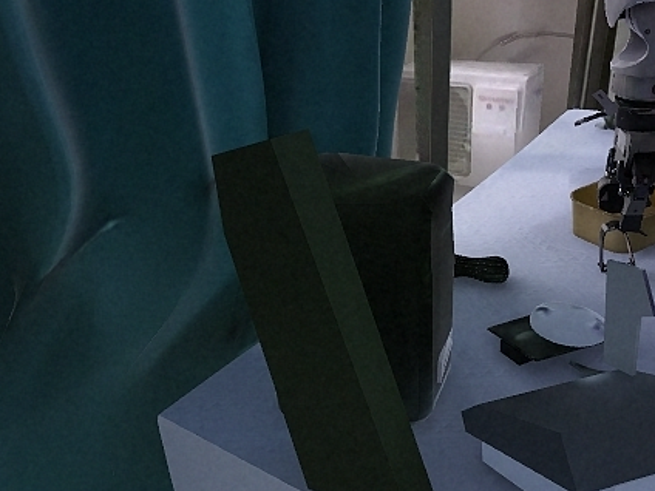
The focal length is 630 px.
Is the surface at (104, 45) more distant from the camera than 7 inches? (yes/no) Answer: yes
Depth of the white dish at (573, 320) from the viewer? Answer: ~25 inches
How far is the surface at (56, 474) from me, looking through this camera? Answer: ~22 inches
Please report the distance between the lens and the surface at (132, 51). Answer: ~18 inches
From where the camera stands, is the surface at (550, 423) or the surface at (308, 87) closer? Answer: the surface at (550, 423)
